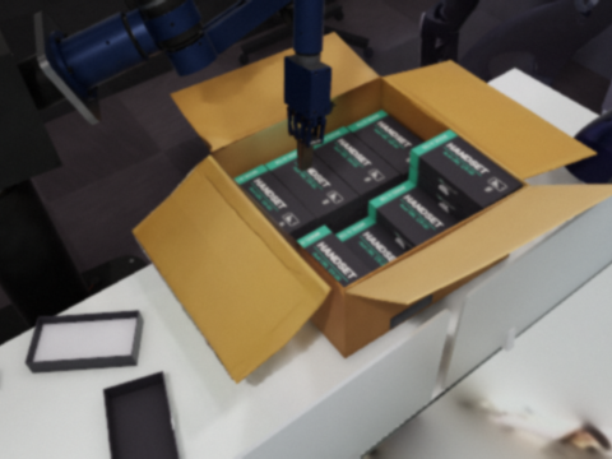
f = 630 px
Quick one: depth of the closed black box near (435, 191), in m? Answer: 1.22 m.
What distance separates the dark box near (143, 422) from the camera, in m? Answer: 1.10 m.
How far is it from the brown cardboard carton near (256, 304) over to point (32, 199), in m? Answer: 0.52 m.
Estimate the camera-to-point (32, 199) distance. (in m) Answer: 1.24 m.
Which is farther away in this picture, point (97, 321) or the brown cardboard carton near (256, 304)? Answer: Point (97, 321).
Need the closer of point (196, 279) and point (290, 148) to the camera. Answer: Point (196, 279).
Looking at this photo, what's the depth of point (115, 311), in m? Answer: 1.22 m.
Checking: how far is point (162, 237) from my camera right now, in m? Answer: 1.22 m.
